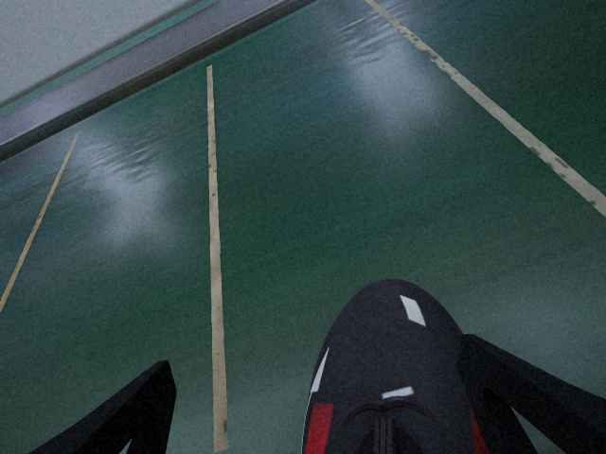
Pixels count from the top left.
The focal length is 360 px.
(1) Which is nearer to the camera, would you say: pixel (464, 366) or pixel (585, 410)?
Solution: Pixel (585, 410).
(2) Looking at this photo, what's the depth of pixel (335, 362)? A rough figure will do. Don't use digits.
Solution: Eighteen centimetres.
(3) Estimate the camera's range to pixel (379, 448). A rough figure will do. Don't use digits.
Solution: Thirteen centimetres.
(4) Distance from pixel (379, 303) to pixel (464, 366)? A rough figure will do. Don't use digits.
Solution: Eight centimetres.
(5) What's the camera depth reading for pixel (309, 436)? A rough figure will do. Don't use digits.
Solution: Seventeen centimetres.
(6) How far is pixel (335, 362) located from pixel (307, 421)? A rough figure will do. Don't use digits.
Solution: Three centimetres.
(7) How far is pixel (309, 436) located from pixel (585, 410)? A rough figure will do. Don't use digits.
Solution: Thirteen centimetres.
